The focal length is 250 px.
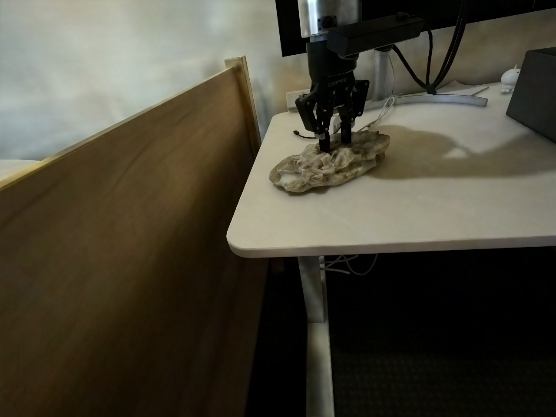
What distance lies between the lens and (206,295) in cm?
49.2

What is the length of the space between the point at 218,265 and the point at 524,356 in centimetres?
110.4

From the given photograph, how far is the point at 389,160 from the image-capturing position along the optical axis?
0.516 m

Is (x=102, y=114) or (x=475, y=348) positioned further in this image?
(x=102, y=114)

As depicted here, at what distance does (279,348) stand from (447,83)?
1.165 meters

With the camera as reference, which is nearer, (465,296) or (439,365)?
(439,365)

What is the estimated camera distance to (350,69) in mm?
379

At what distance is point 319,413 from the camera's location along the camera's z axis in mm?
804

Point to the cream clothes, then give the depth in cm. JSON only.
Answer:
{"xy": [338, 168], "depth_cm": 44.5}

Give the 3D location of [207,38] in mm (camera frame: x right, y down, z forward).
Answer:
(-238, -575, 851)

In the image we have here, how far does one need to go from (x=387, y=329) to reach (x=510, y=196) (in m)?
0.834

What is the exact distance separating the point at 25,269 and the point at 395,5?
2.703ft

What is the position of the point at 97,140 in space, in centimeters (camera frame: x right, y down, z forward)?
(-19.6, -7.4, 27.3)

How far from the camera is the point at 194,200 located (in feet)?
1.554

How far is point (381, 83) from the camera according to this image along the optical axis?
79.9 centimetres

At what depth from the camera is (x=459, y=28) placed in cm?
27.2

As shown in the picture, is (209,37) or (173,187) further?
(209,37)

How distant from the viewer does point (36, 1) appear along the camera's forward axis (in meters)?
0.834
